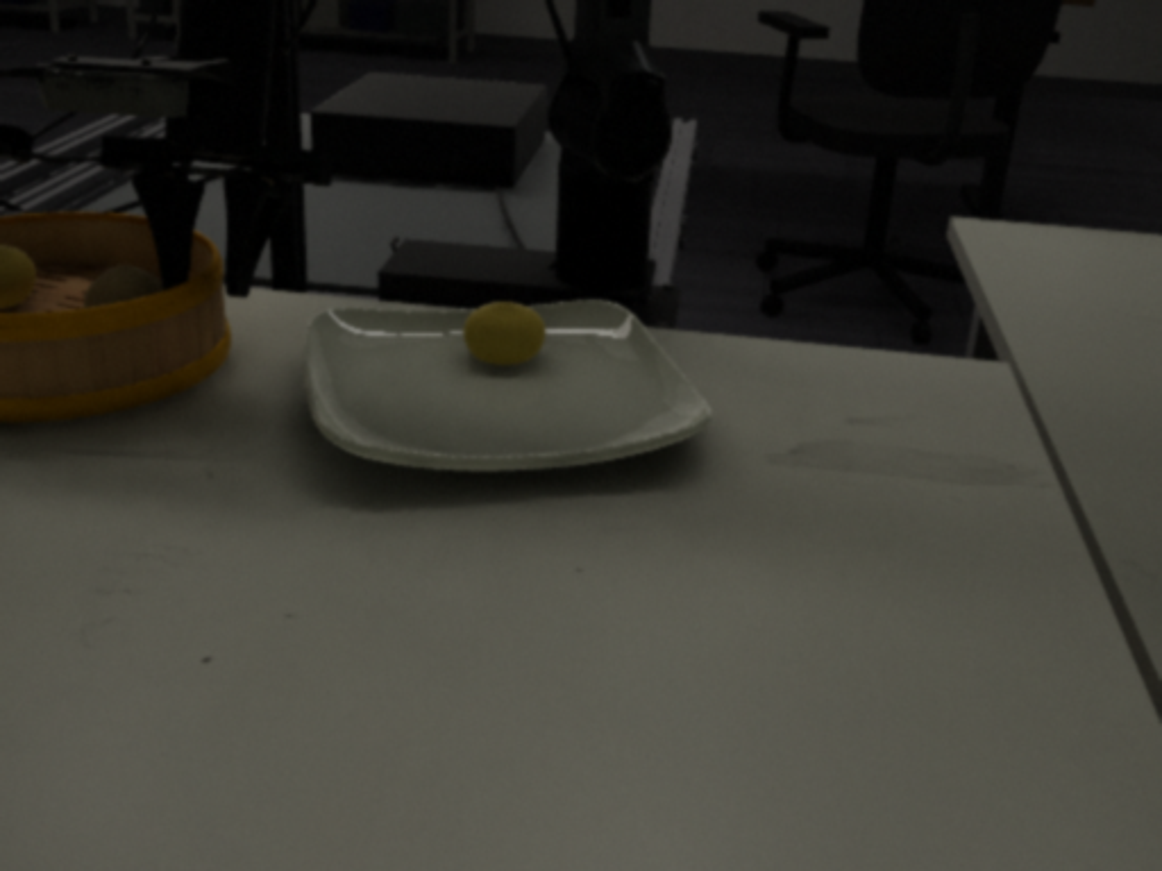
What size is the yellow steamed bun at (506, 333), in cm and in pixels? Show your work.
Real size ~ 5.3 cm
Opposite edges: (462, 333), (544, 333)
Apparent size = 544 - 462 = 82 px
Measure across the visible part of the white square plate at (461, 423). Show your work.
Real size ~ 23.7 cm
Opposite edges: (306, 393), (687, 379)
Apparent size = sqrt((687 - 306)**2 + (393 - 379)**2) = 381 px
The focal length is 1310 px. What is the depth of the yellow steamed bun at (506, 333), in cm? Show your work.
Distance from the camera = focal length * real size / apparent size = 1310 * 5.3 / 82 = 84.7 cm
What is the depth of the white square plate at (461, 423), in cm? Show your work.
Distance from the camera = focal length * real size / apparent size = 1310 * 23.7 / 381 = 81.5 cm
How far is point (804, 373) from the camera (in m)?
0.90
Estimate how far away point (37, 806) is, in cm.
48.1
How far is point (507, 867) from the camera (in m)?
0.47
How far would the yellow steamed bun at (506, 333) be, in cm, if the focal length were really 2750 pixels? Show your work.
Distance from the camera = focal length * real size / apparent size = 2750 * 5.3 / 82 = 177.7 cm
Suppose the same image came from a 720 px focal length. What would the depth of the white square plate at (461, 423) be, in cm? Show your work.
Distance from the camera = focal length * real size / apparent size = 720 * 23.7 / 381 = 44.8 cm
